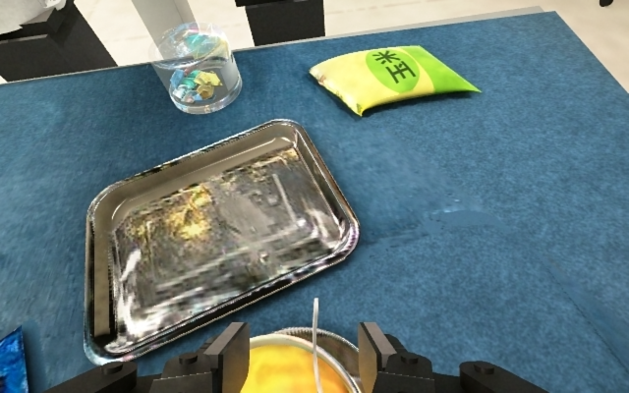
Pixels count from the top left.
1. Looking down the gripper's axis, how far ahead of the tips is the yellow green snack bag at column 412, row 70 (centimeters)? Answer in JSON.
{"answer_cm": 23.4}
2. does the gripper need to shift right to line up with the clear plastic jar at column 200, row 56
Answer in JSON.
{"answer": false}
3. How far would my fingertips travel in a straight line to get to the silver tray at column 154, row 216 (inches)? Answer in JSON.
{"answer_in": 10.9}
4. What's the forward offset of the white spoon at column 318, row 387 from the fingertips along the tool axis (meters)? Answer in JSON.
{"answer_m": 0.048}
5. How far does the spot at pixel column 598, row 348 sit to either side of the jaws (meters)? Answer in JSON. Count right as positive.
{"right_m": 0.228}
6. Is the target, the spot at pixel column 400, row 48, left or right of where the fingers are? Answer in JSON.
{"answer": "right"}
